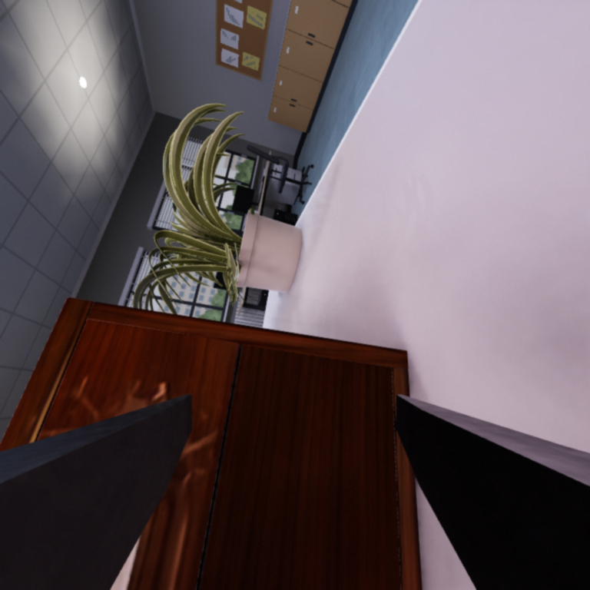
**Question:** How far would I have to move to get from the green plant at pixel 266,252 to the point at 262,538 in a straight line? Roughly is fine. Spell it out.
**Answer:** nineteen inches

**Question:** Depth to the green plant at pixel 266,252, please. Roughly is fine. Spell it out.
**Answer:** twenty-three inches

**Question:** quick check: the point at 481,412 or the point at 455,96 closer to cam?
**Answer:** the point at 481,412

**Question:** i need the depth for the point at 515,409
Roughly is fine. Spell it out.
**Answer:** five inches

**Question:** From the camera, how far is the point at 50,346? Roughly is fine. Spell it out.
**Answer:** five inches

